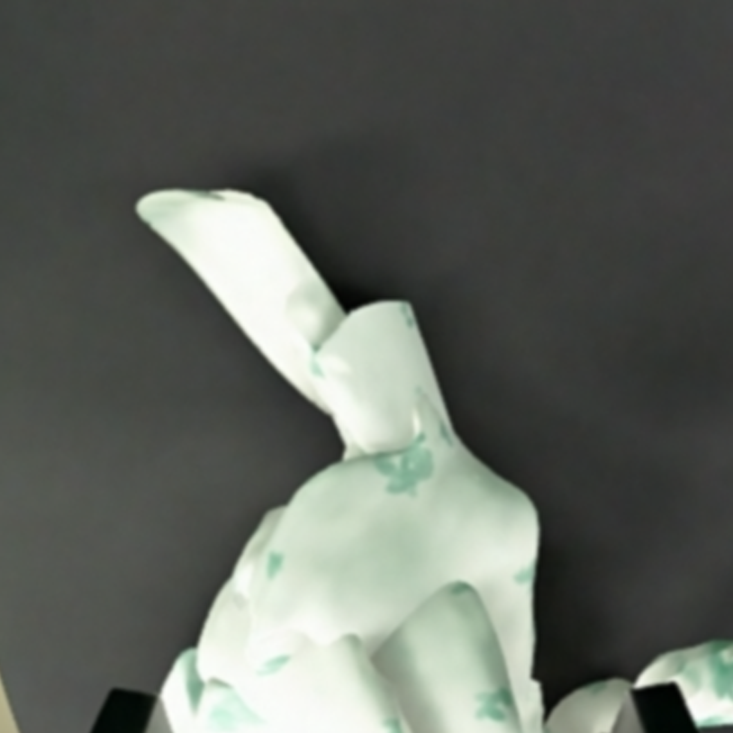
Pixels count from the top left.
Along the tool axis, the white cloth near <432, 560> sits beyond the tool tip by 34 millimeters.
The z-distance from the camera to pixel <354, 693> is 91 millimeters.
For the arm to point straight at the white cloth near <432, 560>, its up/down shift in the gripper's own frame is 7 millimeters up.
